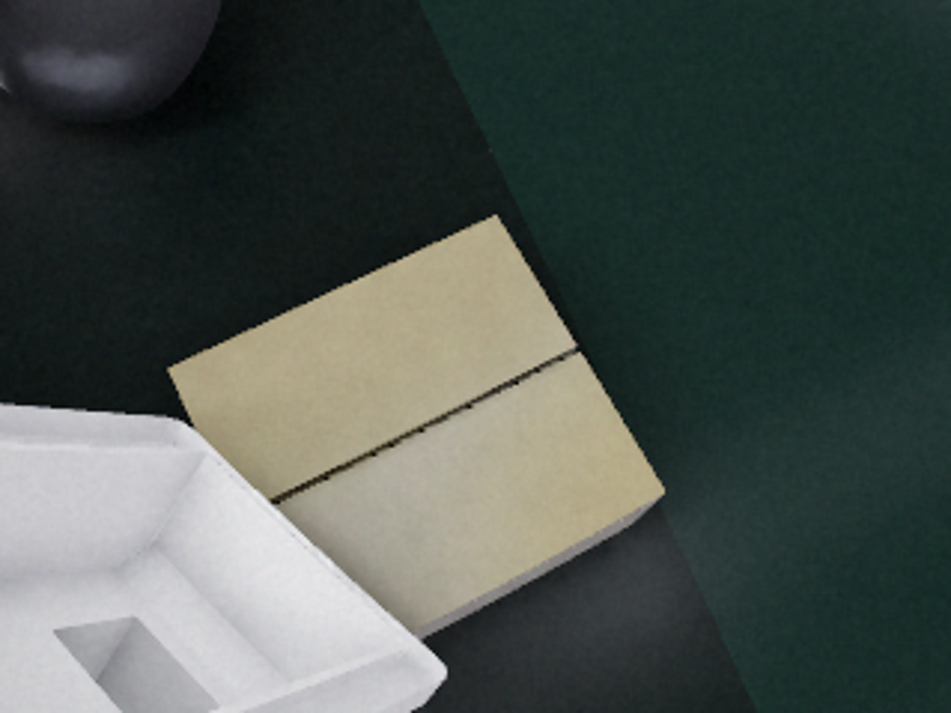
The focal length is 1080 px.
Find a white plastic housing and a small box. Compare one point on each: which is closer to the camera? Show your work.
White plastic housing: pixel (123, 601), depth ~ 24.4 cm
Small box: pixel (406, 368), depth ~ 28.0 cm
Compare the depths: 24.4 < 28.0
Answer: white plastic housing
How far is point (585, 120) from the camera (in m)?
0.371
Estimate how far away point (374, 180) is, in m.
0.355
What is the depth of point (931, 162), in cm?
37.5
